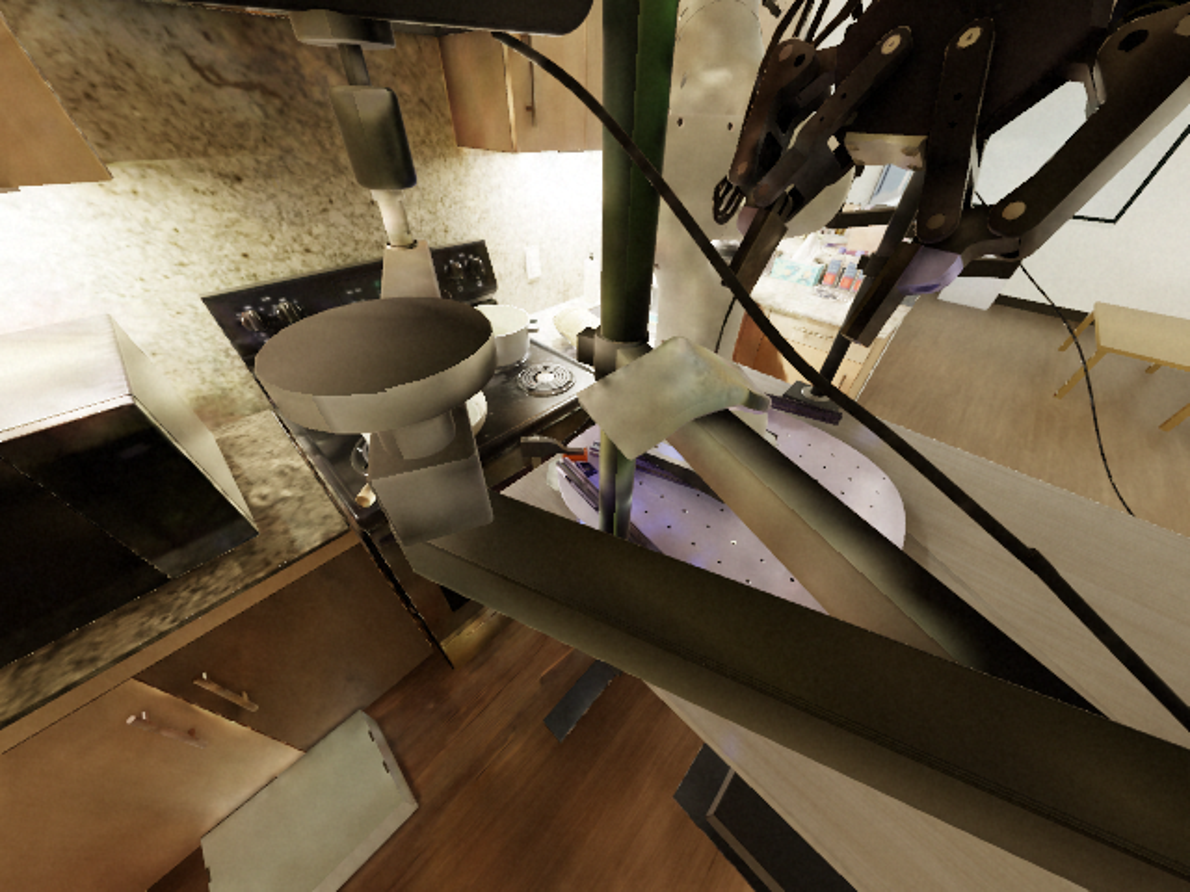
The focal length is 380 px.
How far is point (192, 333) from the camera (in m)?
0.938
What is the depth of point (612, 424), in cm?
17.5
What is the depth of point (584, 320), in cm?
138.8
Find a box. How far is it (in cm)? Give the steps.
Location: (283, 839)
Edges: (272, 780), (350, 876)
Span in the image = √((350 − 272)² + (876 − 780)²) = 124 px
True span ≈ 32.2 cm
Depth = focal length × true span / span in the image = 380 × 32.2 / 124 = 98.7 cm
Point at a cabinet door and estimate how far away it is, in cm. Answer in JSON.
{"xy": [307, 630], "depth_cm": 89.8}
